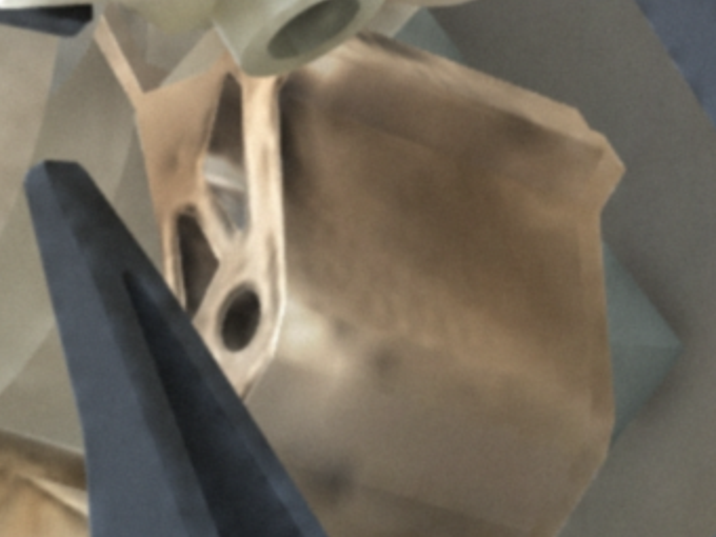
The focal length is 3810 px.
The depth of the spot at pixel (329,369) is 52.5 centimeters.
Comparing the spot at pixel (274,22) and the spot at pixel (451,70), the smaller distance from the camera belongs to the spot at pixel (274,22).
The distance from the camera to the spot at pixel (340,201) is 53.5 centimeters.
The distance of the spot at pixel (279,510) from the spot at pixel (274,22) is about 5.8 centimeters.
